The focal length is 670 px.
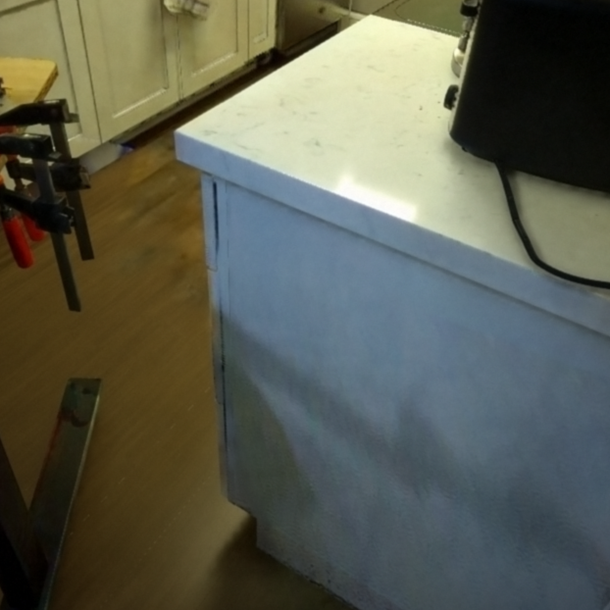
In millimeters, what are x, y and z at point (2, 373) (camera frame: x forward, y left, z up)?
(1665, 754, -170)

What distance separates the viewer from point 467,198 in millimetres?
695

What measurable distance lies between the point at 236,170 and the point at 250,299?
21.8 cm

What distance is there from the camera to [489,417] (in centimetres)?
78.9

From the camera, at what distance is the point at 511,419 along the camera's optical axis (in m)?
0.772

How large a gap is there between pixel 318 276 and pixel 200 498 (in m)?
0.811

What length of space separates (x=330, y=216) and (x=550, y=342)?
262mm

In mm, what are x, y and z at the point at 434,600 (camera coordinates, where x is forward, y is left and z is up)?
(1101, -214, -486)

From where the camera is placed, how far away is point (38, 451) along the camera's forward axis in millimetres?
1505

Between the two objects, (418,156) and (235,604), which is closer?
(418,156)

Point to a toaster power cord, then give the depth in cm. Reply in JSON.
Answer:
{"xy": [533, 257], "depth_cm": 61.5}

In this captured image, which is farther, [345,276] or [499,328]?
[345,276]

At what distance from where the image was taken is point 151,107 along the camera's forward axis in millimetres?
2413

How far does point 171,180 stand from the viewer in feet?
7.669

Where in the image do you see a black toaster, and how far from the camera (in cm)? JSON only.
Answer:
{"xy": [559, 105], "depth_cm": 65.7}

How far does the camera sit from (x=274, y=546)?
132.1 centimetres

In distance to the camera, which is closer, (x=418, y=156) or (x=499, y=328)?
(x=499, y=328)

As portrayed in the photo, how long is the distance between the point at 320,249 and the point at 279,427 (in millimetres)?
379

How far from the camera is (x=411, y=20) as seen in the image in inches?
42.41
